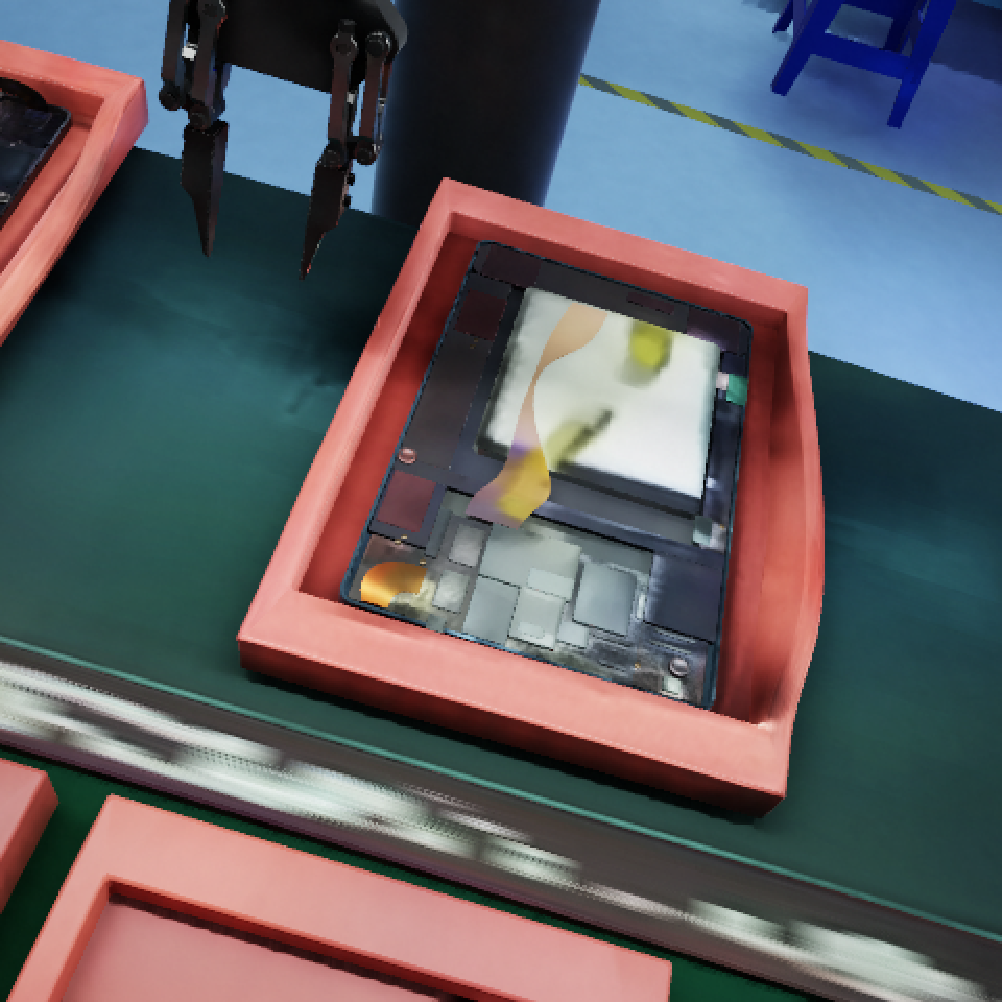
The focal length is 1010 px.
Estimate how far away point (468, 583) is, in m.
0.45
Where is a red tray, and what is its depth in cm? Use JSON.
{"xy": [585, 723], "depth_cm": 40.6}
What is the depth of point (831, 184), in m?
2.10
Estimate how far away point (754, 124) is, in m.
2.18
